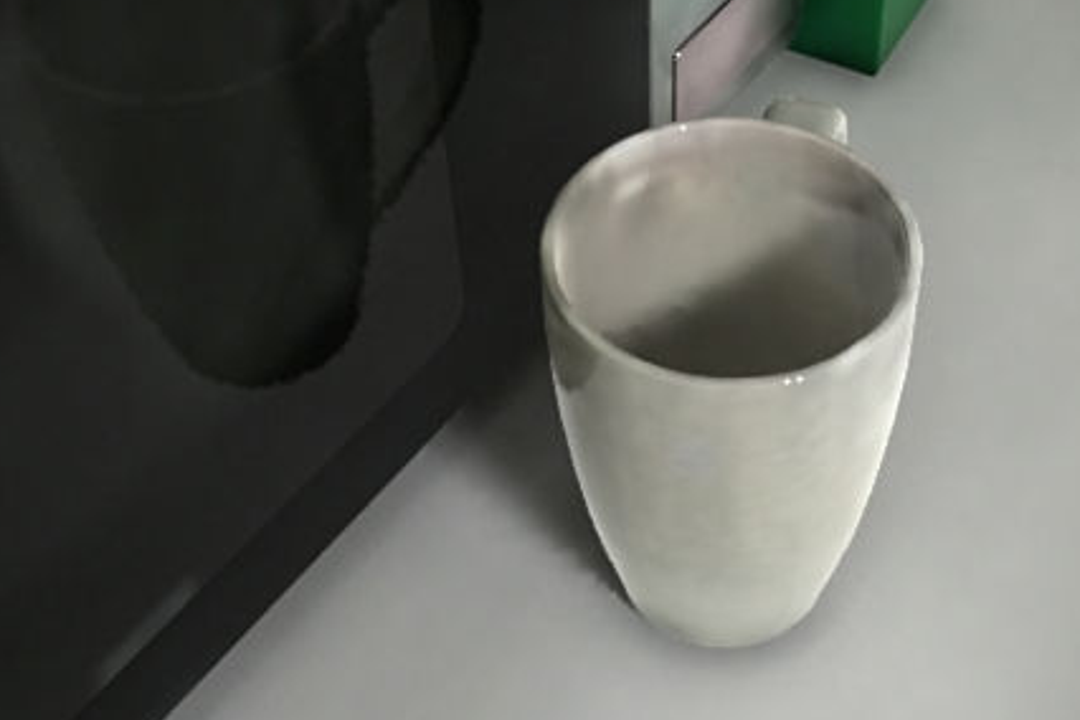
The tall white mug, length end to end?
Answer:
~10.7 centimetres
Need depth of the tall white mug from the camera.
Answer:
~40.8 centimetres
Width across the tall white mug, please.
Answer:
~6.8 centimetres
